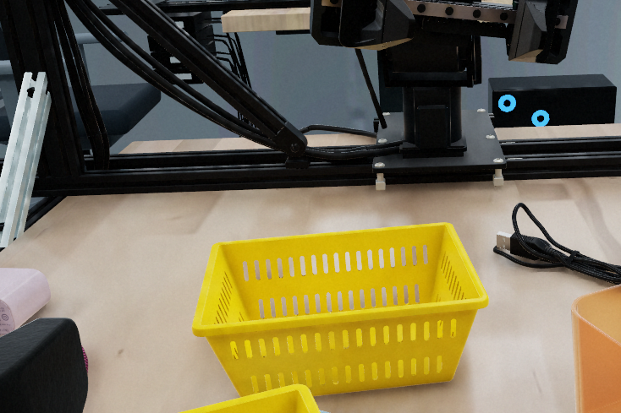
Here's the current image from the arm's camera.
Which of the yellow bin @ <327, 354> and the black bundled cable @ <517, 247> is at the greater distance from the camera?
(a) the yellow bin
(b) the black bundled cable
Answer:
b
I'd like to know the width of the yellow bin @ <327, 354>.
(a) 12.1 in
(b) 6.0 in
(c) 1.4 in
(d) 2.9 in
Answer:
b
